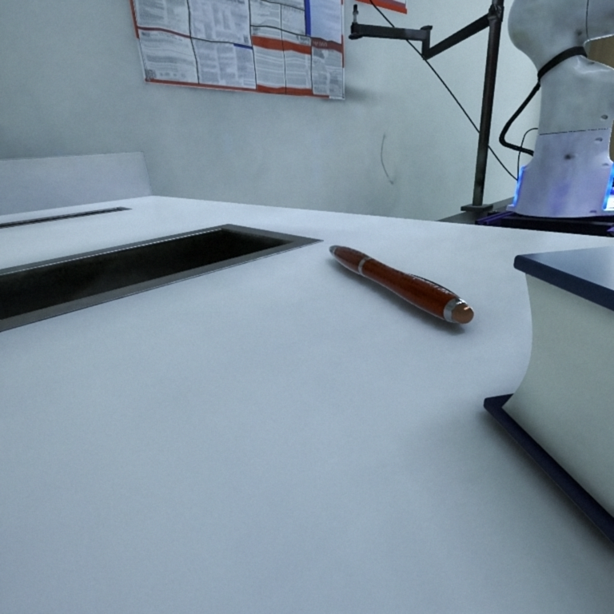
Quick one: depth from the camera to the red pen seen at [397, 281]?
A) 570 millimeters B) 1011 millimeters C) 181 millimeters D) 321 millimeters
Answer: C)
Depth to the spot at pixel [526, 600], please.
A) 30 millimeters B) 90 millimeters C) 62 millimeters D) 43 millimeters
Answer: C)
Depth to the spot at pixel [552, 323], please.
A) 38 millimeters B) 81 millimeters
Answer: B)
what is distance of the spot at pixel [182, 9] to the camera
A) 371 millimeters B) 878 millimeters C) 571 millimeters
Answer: B)
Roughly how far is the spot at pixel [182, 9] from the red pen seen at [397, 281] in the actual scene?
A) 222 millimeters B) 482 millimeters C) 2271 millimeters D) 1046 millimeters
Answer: D)
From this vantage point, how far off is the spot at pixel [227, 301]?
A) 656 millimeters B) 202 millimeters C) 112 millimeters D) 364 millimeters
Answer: B)
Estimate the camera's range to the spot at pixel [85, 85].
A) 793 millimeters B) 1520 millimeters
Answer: A)
